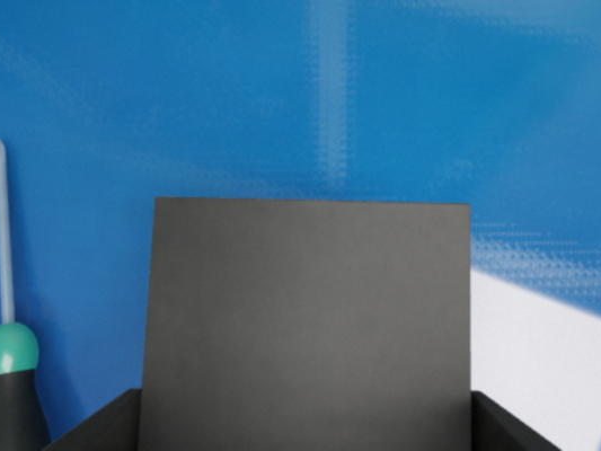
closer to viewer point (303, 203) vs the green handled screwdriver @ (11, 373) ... point (303, 203)
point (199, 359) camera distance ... 11 cm
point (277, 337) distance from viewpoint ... 11 cm
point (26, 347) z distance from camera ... 18 cm
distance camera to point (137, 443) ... 11 cm
